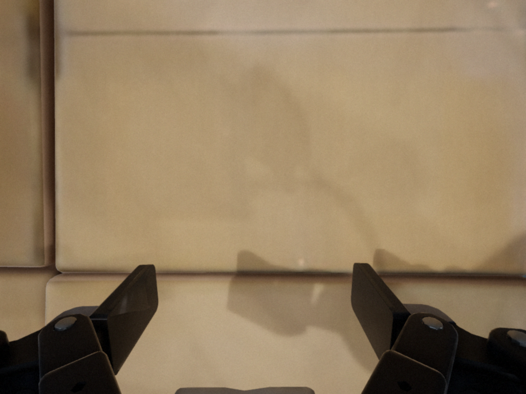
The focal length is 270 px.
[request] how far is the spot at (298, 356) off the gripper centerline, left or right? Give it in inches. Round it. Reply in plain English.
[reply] Approximately 1 inch right.
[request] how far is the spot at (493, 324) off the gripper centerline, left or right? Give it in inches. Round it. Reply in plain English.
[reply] Approximately 6 inches right.
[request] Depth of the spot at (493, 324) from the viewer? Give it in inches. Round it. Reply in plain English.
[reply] It's about 7 inches away.
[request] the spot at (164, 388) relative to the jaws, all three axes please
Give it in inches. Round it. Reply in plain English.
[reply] That's 2 inches left, 4 inches down and 1 inch forward.
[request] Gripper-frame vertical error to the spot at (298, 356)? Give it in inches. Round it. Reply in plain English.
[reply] Moving 3 inches down aligns it.
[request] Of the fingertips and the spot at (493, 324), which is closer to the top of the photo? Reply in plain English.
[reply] The fingertips are nearer the top of the photo than the spot at (493, 324).
